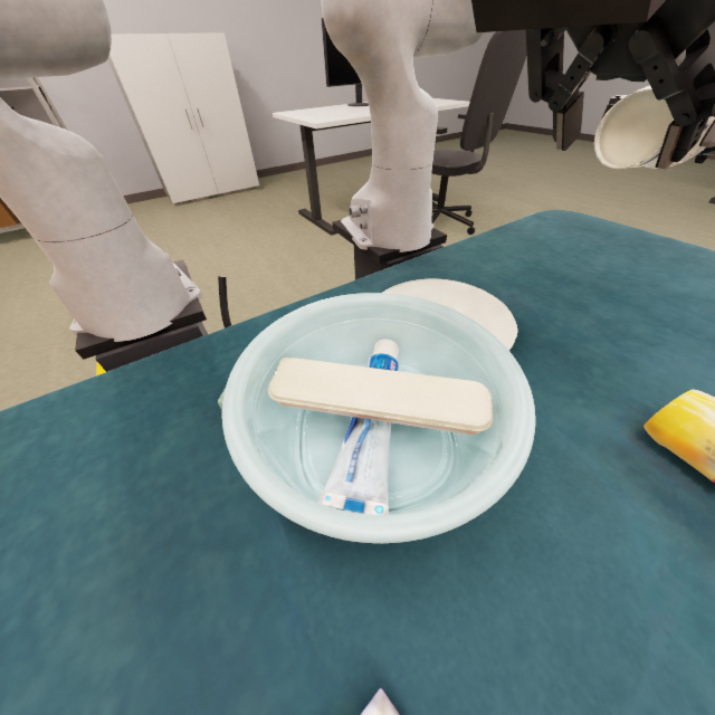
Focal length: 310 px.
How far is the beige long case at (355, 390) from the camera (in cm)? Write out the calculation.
Physical size ≈ 20.1 cm
Edges: (271, 379), (492, 410)
Size in the image = √((492 - 271)² + (410 - 379)²) = 223 px
Depth = focal length × physical size / size in the image = 310 × 20.1 / 223 = 27.9 cm
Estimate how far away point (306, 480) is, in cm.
29.6
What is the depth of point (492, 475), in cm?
20.5
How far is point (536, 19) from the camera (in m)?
0.156
